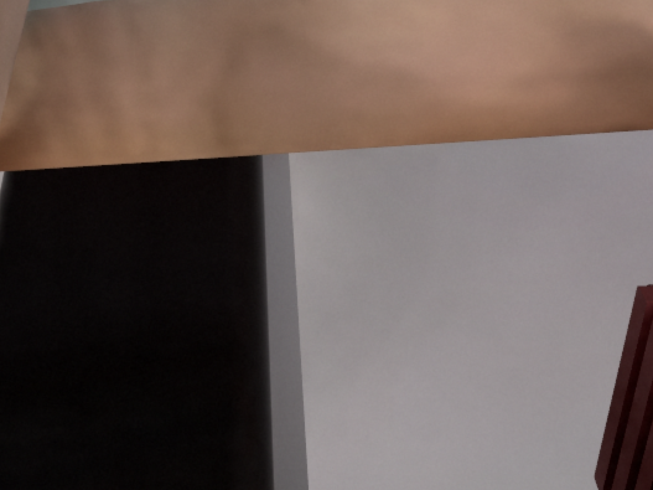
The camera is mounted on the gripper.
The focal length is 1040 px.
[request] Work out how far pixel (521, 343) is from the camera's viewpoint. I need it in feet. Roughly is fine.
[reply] The depth is 5 feet.
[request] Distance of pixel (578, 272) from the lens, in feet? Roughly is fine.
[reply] About 4 feet from the camera.
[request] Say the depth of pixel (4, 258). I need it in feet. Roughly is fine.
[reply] 2 feet, roughly.
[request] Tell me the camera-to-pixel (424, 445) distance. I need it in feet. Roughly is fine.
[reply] 5 feet or so.
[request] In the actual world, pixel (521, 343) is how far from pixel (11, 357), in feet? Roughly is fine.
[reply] They're about 3 feet apart.
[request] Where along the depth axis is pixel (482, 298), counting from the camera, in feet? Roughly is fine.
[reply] The camera is 4 feet from pixel (482, 298).
